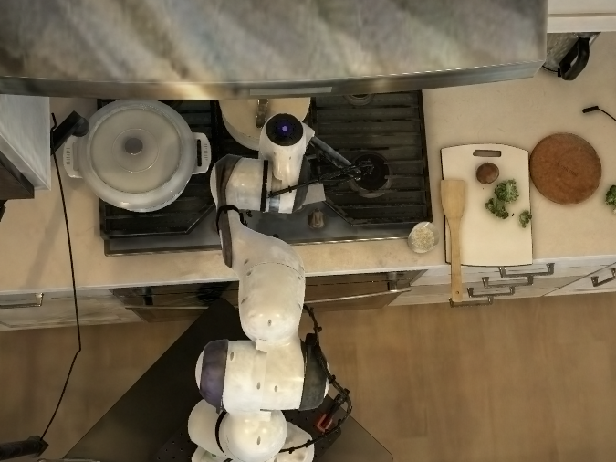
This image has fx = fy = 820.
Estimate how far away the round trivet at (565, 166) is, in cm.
210.7
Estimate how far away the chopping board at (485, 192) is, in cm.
205.0
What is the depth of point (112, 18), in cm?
107.7
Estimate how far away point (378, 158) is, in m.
1.98
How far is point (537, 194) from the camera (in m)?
2.03
